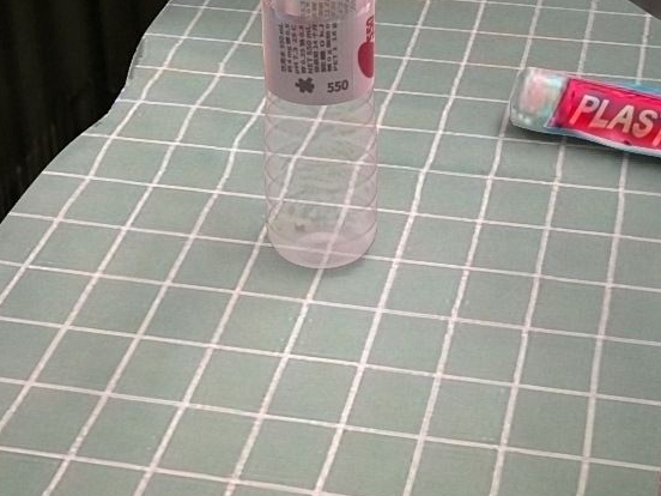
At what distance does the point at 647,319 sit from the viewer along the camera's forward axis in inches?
32.76

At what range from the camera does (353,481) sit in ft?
2.403

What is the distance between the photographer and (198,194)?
0.939 m

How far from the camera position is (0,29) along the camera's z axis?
5.281ft

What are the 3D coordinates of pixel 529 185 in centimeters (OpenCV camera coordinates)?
(11.5, -3.6, 94.3)

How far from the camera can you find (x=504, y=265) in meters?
0.875

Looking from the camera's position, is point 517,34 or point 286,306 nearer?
point 286,306

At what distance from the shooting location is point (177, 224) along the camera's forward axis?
0.913 metres

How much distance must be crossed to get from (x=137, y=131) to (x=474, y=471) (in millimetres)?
366

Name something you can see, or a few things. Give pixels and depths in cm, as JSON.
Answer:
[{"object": "clear plastic water bottle", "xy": [332, 186], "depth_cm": 83.5}]

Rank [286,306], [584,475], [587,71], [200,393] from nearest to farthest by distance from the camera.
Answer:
[584,475] < [200,393] < [286,306] < [587,71]

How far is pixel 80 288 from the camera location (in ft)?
2.827

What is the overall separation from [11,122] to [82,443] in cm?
96.0

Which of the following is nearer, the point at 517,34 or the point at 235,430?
the point at 235,430

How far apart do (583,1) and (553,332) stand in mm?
397

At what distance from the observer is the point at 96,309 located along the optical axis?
33.28 inches

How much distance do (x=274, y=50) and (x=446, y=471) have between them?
0.734 feet

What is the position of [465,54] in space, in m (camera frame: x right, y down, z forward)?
(0.089, -0.128, 1.084)
